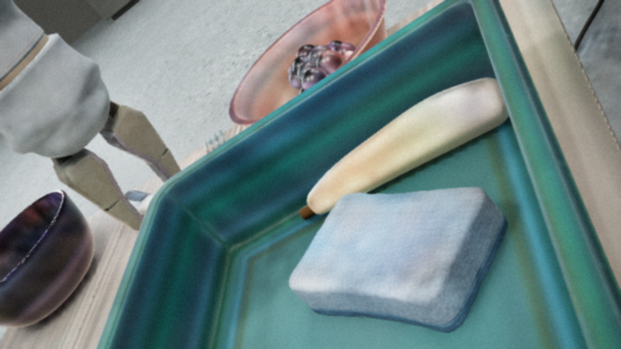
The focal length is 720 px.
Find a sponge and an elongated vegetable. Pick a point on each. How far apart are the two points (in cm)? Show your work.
Sponge: pixel (441, 255), depth ≈ 33.8 cm
Elongated vegetable: pixel (367, 162), depth ≈ 44.6 cm
Gap in the image plane ≈ 5.2 cm
Depth gap = 44.6 - 33.8 = 10.8 cm
Distance = √(gap in the image plane² + depth gap²) = √(5.2² + 10.8²) = 12.0 cm
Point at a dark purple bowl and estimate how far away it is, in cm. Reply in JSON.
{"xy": [48, 234], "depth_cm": 63.3}
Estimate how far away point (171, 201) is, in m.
0.51
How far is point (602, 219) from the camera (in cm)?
33.2
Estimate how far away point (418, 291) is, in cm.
33.2
